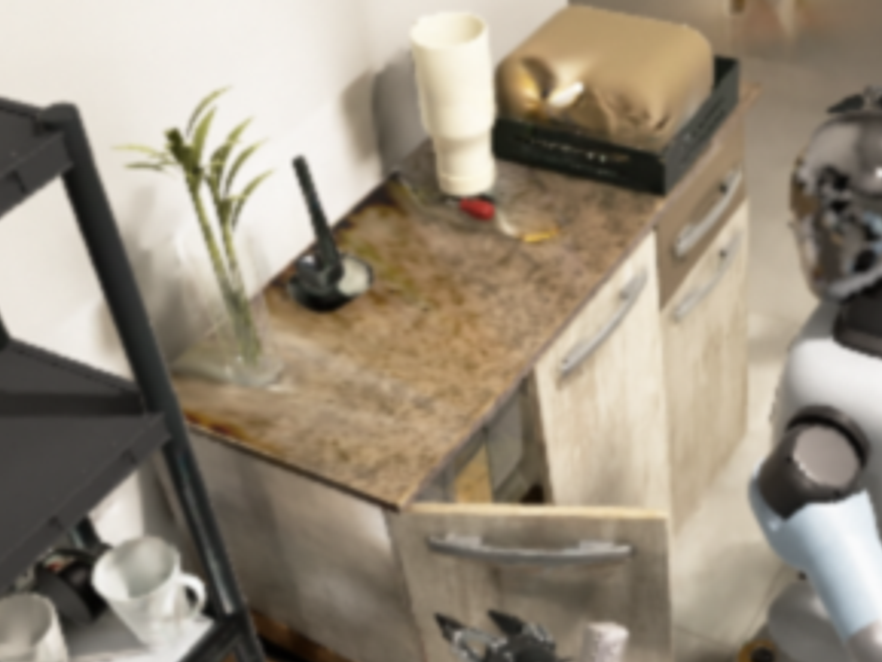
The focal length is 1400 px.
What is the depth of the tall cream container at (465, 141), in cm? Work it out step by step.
Actual size ≈ 25.8 cm
Edges: (446, 12), (464, 194)
Apparent size = sqrt((464 - 446)^2 + (194 - 12)^2) = 183 px
Depth = focal length * actual size / apparent size = 1400 * 25.8 / 183 = 197.4 cm
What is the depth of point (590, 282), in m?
1.915
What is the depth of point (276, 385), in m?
1.812
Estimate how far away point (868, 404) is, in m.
1.594
